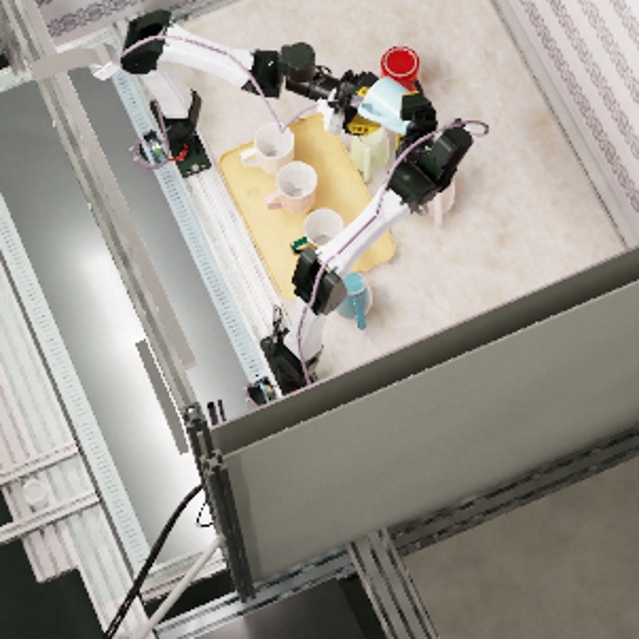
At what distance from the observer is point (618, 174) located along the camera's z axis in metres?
3.44

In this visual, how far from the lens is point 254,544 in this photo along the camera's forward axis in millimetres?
2903

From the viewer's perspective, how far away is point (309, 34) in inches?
142.59

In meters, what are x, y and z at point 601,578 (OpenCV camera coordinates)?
(0.556, 0.511, 3.198)

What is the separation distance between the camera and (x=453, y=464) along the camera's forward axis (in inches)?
117.80

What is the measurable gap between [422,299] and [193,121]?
60.5 centimetres

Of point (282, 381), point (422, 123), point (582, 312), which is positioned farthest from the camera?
point (282, 381)

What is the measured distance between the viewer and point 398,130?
3115mm

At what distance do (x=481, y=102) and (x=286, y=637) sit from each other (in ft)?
4.06

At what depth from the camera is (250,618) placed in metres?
3.17

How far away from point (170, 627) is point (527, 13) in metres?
1.53

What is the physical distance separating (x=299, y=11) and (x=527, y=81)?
527 millimetres

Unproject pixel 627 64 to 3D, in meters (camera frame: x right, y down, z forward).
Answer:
(0.587, -0.485, 3.183)

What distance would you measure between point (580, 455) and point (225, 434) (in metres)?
1.18

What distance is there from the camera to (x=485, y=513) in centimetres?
330.6

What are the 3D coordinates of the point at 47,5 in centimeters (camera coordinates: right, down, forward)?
(-58.1, -67.0, 346.5)

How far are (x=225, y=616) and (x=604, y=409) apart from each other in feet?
2.76

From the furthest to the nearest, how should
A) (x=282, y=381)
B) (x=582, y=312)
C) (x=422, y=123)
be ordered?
(x=282, y=381)
(x=422, y=123)
(x=582, y=312)

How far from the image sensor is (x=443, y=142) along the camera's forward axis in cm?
294.8

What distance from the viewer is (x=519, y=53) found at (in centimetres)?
362.6

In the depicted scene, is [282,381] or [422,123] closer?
[422,123]

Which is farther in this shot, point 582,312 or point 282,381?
point 282,381
